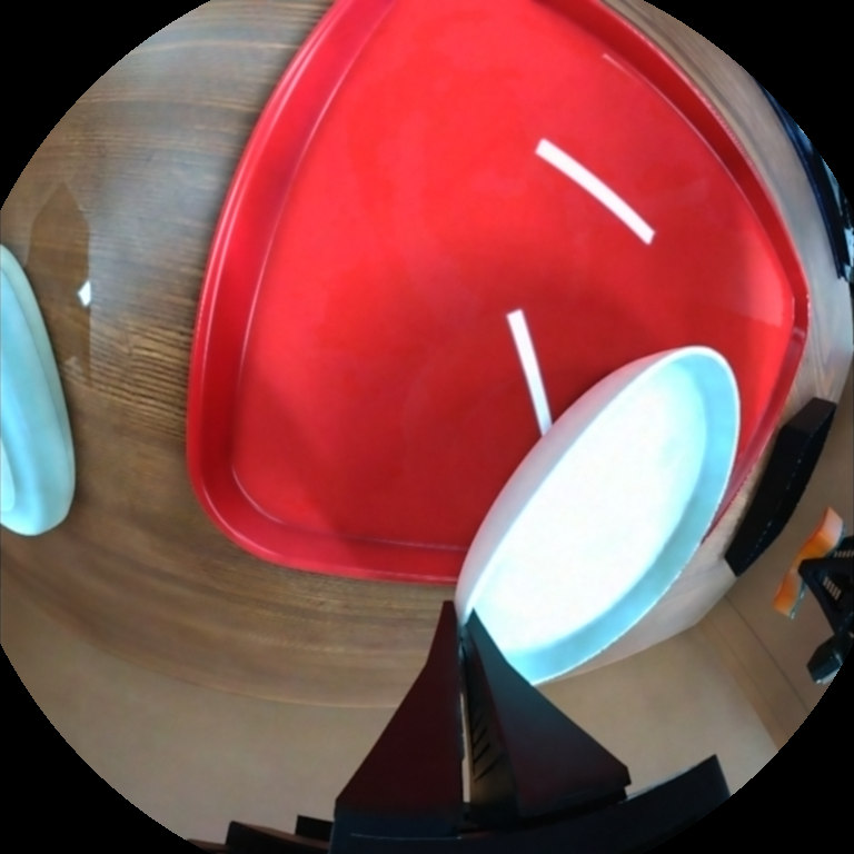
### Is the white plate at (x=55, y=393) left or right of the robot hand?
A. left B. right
A

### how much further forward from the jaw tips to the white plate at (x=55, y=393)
9 millimetres

